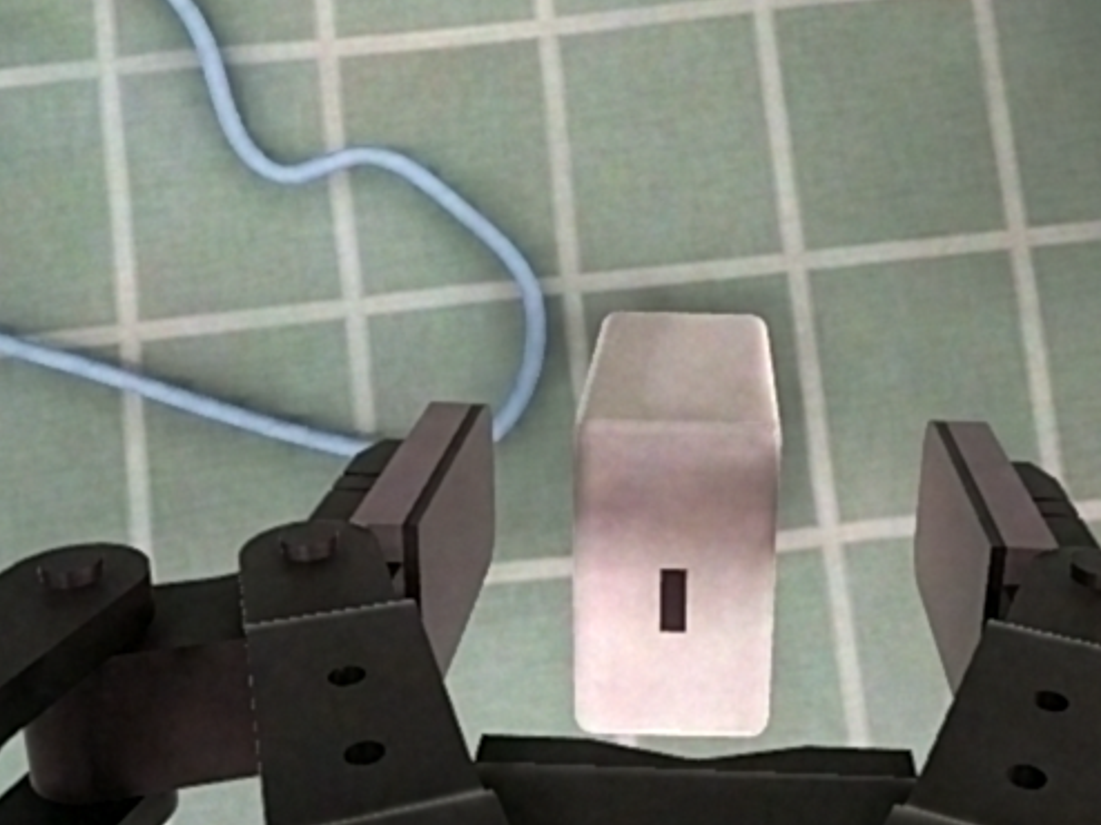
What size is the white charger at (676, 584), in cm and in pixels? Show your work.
True span ≈ 6.2 cm
Edge pixels: (676, 312), (676, 735)
Span in the image = 735 - 312 = 423 px
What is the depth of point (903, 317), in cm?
21.8
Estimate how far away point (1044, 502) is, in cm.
13.9
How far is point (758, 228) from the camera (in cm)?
21.9
